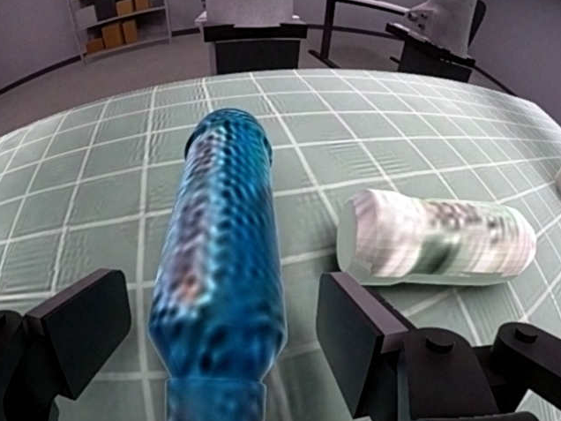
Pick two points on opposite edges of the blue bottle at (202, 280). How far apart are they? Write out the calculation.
True size: about 3.6 cm
Opposite edges: (155, 284), (282, 274)
Size in pixels = sqrt((282 - 155)^2 + (284 - 274)^2) = 127 px
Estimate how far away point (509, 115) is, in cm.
26.2
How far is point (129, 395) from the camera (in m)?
0.076
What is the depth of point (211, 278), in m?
0.063
